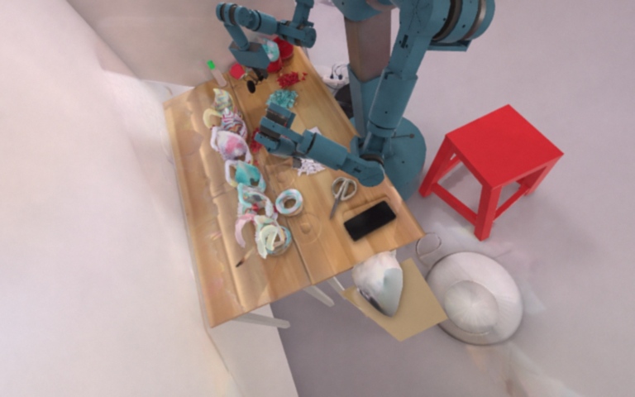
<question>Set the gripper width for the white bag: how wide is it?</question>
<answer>5.5 inches</answer>
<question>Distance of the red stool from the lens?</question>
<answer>49.9 inches</answer>
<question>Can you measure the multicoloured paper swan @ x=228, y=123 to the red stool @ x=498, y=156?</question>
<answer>46.6 inches</answer>
